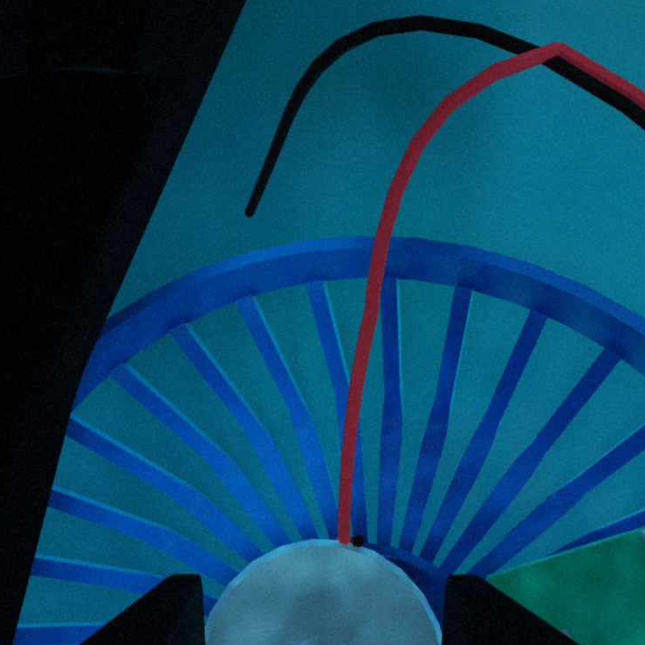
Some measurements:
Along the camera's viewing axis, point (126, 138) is 6.1 centimetres out.
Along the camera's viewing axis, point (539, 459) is 9.4 centimetres out.
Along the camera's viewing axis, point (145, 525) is 9.6 centimetres out.
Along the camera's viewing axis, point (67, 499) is 8.5 centimetres out.
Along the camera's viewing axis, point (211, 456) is 9.9 centimetres out.
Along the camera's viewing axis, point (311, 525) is 9.8 centimetres out.
